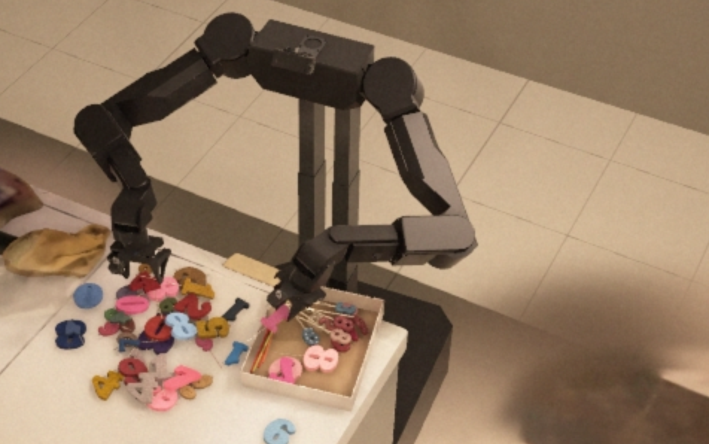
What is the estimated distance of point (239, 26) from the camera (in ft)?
9.92

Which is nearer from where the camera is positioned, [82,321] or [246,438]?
[246,438]

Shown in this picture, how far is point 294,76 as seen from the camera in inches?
117.56

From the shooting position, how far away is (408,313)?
3.97 metres

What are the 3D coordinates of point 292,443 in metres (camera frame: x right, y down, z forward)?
(-0.127, 0.455, 2.729)

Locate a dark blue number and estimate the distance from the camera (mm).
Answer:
(60, 328), 2925 mm

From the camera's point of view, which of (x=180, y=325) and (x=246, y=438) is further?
(x=180, y=325)

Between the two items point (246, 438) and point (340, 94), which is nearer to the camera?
point (246, 438)

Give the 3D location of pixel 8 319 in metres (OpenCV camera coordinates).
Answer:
(-0.775, 0.218, 2.956)

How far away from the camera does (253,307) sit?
9.848ft

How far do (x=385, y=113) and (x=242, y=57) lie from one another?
1.196ft

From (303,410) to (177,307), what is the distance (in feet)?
1.30

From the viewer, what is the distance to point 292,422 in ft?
9.08

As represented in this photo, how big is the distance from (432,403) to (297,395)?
4.067ft

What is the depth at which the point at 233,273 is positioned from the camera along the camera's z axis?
121.26 inches

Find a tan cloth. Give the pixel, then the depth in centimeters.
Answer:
[43,249], 304.9 centimeters

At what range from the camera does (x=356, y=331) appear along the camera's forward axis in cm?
295.5

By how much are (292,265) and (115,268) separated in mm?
375

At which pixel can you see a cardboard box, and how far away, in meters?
(313, 388), 2.834 meters

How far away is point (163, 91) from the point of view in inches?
118.72
